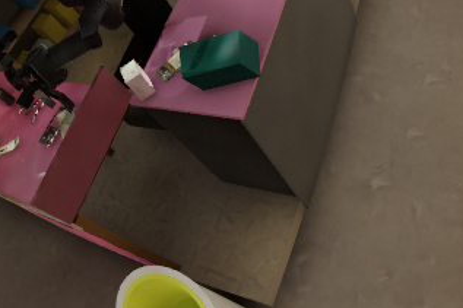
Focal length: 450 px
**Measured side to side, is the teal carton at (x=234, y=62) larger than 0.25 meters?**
Nope

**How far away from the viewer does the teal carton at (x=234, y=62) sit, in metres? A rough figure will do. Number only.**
1.3

